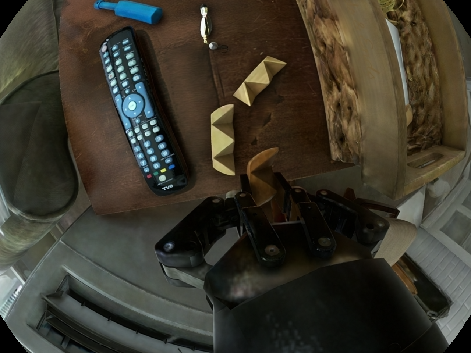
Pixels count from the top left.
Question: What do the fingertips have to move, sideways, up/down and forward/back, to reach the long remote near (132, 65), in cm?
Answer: Left by 12.8 cm, up by 12.1 cm and forward by 3.4 cm.

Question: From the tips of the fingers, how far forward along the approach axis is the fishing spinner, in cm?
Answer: 6.5 cm.

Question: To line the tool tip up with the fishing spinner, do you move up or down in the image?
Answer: Up.

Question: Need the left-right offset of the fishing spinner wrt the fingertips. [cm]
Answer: Left by 5.1 cm.

